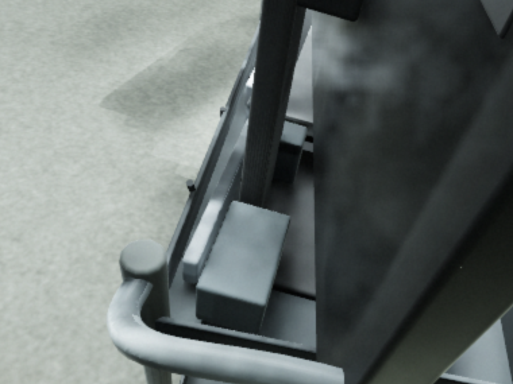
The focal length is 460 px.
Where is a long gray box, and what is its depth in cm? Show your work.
Pixel: (240, 264)
Opposite edges: (223, 325), (257, 207)
Apparent span = sqrt((257 - 223)^2 + (325 - 207)^2) = 123 px
Real span: about 11.5 cm
Depth = focal length * real span / apparent span = 460 * 11.5 / 123 = 43.0 cm
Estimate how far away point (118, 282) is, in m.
1.34
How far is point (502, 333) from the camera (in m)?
0.49
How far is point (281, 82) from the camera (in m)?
0.38
